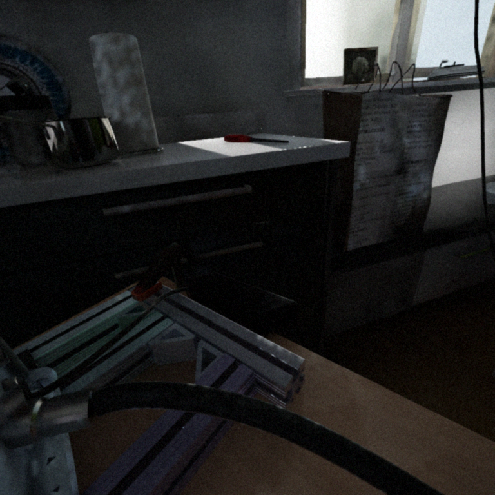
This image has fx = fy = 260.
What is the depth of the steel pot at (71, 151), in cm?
55.2
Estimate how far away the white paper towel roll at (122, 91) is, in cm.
70.3
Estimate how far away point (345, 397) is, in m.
0.249
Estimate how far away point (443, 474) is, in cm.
19.2
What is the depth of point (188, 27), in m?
0.983
